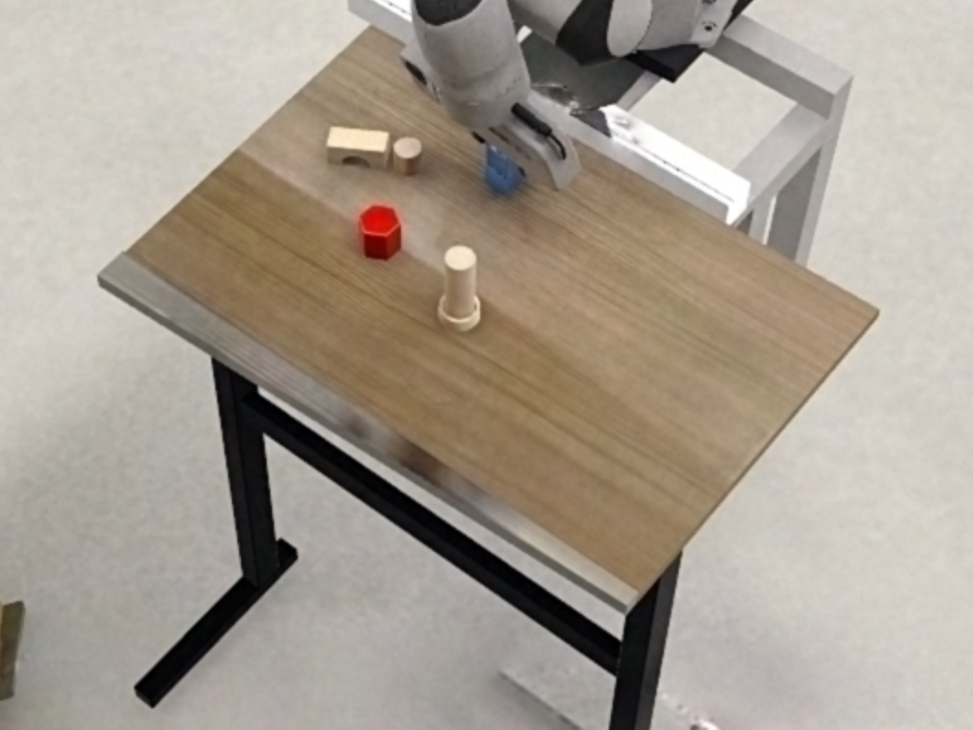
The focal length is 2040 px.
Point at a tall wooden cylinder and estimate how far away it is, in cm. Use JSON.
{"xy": [462, 267], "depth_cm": 189.9}
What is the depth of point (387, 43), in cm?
220.8
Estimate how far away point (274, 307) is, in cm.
198.6
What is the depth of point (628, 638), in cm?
199.8
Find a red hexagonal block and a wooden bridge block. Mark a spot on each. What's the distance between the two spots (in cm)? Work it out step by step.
Red hexagonal block: pixel (374, 228), depth ≈ 199.4 cm
Wooden bridge block: pixel (341, 148), depth ≈ 207.9 cm
Difference across the image ≈ 9.2 cm
Depth difference = 207.9 - 199.4 = 8.5 cm
Straight-line distance = sqrt(difference across the image^2 + depth difference^2) = sqrt(9.2^2 + 8.5^2) = 12.5 cm
